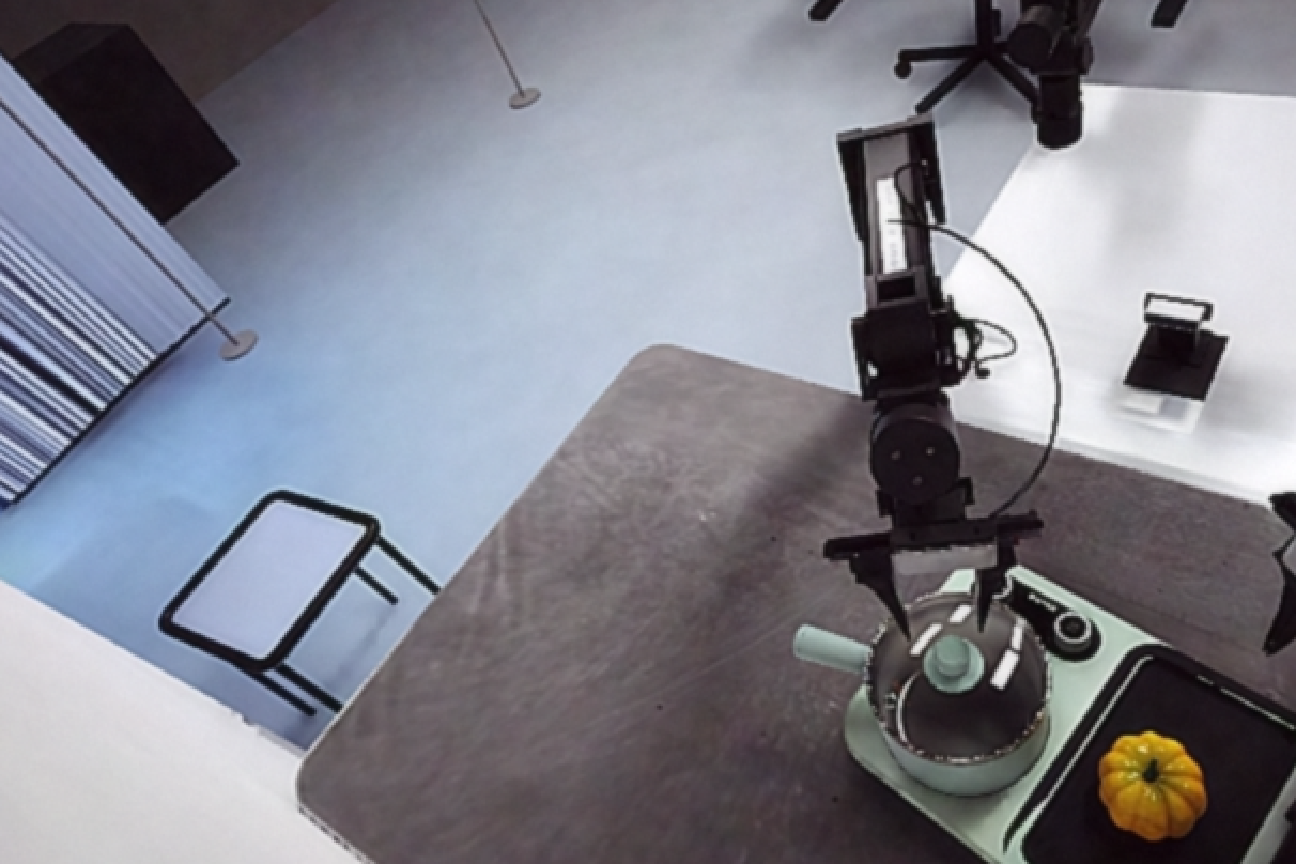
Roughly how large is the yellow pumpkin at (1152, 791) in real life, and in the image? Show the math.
Physical size ≈ 8.5 cm
Edges: (1152, 731), (1152, 840)
Size in the image = 840 - 731 = 109 px
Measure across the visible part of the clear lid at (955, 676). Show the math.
Physical size ≈ 15.7 cm
Edges: (864, 676), (1050, 676)
Size in the image = 1050 - 864 = 186 px
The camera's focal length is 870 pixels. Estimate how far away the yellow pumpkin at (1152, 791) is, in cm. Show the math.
Depth = focal length · physical size / size in the image = 870 · 8.5 / 109 = 67.8 cm
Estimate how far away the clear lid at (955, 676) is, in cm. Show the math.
Depth = focal length · physical size / size in the image = 870 · 15.7 / 186 = 73.4 cm
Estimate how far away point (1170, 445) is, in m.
1.01
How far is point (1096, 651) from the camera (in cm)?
82.8
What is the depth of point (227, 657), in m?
1.57
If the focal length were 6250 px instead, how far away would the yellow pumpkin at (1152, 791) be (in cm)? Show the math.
Depth = focal length · physical size / size in the image = 6250 · 8.5 / 109 = 487.4 cm
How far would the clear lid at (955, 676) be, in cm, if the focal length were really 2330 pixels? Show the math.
Depth = focal length · physical size / size in the image = 2330 · 15.7 / 186 = 196.7 cm
